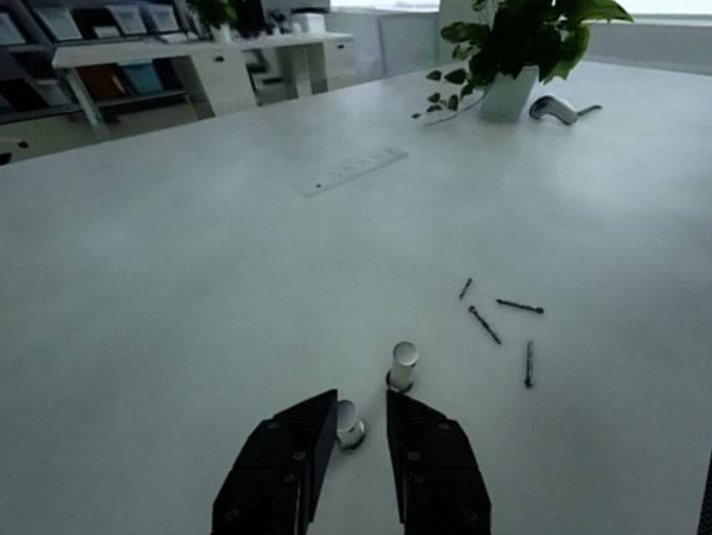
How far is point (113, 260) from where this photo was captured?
385 millimetres

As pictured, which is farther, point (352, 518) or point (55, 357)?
point (55, 357)

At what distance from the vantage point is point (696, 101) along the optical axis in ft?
2.602

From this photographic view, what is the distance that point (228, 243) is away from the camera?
398mm

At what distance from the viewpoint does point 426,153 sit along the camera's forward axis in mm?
597

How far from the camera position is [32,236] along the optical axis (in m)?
0.438

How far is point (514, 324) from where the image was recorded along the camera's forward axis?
26.6 cm

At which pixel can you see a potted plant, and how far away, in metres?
(523, 18), 0.580 metres

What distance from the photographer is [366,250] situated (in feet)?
1.207

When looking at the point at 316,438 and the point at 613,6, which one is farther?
the point at 613,6

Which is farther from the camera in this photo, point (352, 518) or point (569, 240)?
point (569, 240)

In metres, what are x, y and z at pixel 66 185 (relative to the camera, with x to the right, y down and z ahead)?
(-0.606, -0.170, 0.563)

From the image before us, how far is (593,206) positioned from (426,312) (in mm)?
399

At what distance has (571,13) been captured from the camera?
1.993 ft

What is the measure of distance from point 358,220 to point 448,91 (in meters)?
0.923

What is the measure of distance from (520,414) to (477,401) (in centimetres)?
3.8

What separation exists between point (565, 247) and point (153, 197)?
28.96 inches

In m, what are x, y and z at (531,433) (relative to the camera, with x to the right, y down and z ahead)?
(0.154, 0.145, 0.193)
